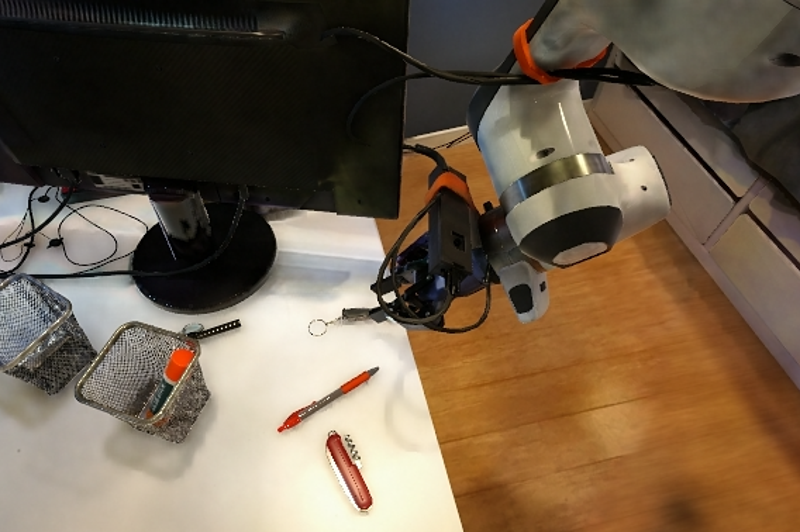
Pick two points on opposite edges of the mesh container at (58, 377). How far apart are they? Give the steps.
Actual span ≈ 10.0 cm
Edges: (0, 371), (56, 291)
Span in the image = √((56 - 0)² + (371 - 291)²) = 98 px
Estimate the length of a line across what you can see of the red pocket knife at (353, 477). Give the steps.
Actual span ≈ 9.6 cm
Edges: (331, 430), (368, 510)
Span in the image = √((368 - 331)² + (510 - 430)²) = 88 px
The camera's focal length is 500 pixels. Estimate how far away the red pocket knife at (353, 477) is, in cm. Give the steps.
Distance from the camera = focal length × actual span / span in the image = 500 × 9.6 / 88 = 54.5 cm
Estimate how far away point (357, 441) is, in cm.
58.9
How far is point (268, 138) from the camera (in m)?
0.533
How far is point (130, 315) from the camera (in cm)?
68.1
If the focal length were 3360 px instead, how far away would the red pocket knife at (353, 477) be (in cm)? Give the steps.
Distance from the camera = focal length × actual span / span in the image = 3360 × 9.6 / 88 = 366.5 cm
